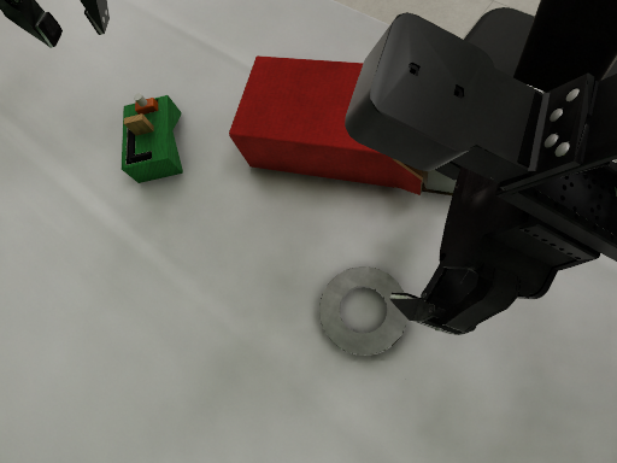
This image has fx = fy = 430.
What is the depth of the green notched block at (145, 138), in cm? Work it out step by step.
Physical size ≈ 6.1 cm
Edges: (121, 139), (174, 138)
Size in the image = sqrt((174 - 121)^2 + (139 - 138)^2) = 53 px
Depth = focal length * physical size / size in the image = 430 * 6.1 / 53 = 49.5 cm
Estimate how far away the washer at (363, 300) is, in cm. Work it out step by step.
Physical size ≈ 8.2 cm
Edges: (363, 266), (363, 355)
Size in the image = 355 - 266 = 89 px
Depth = focal length * physical size / size in the image = 430 * 8.2 / 89 = 39.6 cm
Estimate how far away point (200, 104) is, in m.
0.532
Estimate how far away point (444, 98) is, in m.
0.167
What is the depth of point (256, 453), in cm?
38.0
